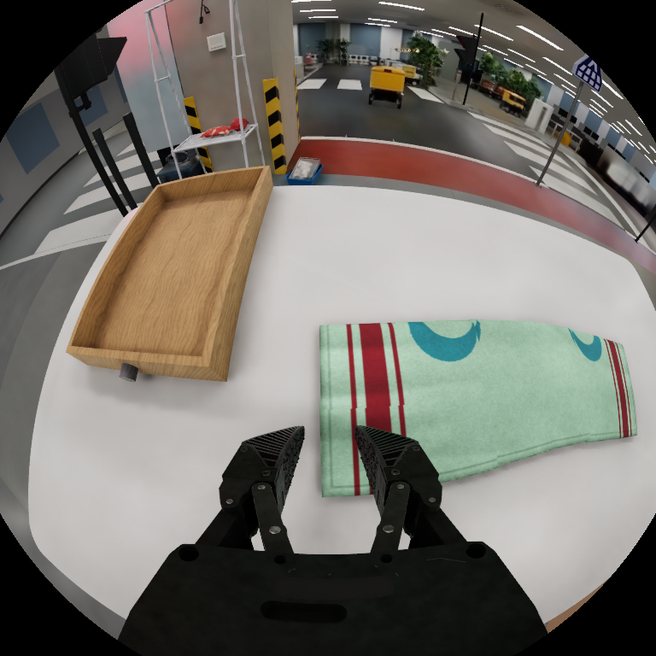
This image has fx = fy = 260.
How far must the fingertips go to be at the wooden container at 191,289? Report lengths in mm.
Close to 207 mm.
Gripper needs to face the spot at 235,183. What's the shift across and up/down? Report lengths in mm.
Roughly 141 mm to the left and 285 mm up.
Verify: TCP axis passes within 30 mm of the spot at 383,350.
No
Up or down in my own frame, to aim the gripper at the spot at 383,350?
To aim directly at the spot at 383,350, the end effector must shift, in its own frame, up.
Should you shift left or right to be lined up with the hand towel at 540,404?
For the hand towel, it's right.
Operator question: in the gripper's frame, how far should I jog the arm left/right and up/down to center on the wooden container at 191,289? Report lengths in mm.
The in-plane displacement from the gripper axis to the wooden container at 191,289 amounts to 150 mm to the left and 113 mm up.
